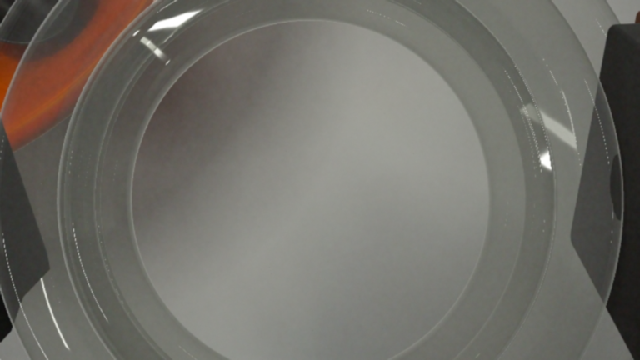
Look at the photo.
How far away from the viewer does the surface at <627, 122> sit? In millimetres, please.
60 millimetres
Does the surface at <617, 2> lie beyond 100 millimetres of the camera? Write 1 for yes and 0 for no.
1
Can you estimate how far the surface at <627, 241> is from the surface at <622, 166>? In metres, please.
0.007 metres
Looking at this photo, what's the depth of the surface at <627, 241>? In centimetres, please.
6.0 centimetres
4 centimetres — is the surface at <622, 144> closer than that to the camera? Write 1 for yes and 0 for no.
0
